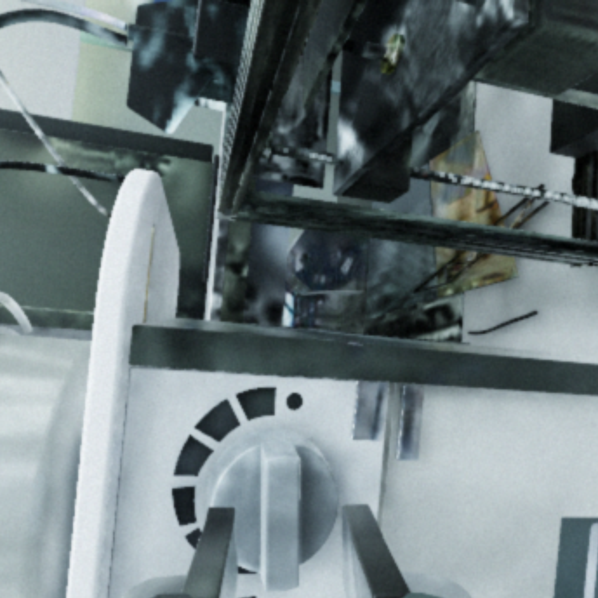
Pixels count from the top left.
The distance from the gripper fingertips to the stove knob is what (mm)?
Approx. 7 mm.
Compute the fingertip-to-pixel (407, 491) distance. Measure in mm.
Approx. 62 mm.
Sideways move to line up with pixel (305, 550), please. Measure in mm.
6 mm right.
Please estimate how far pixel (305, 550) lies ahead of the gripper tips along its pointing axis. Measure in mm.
Approx. 18 mm.
